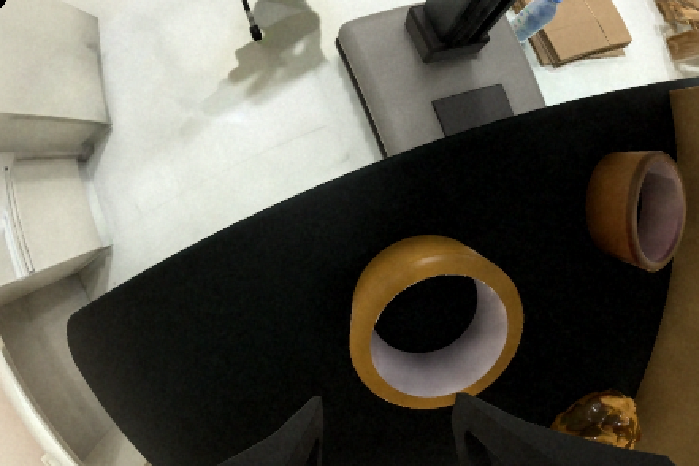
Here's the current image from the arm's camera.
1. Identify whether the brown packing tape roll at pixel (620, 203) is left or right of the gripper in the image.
right
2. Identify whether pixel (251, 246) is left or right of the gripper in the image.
left
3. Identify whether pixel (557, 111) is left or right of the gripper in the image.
right
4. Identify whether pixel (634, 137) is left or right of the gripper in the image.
right
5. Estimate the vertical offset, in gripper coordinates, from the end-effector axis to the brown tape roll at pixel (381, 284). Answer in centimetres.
up by 3.1 centimetres
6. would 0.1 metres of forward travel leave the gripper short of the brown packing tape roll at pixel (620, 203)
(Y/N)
N
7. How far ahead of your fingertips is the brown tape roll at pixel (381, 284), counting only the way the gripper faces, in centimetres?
4.9 centimetres
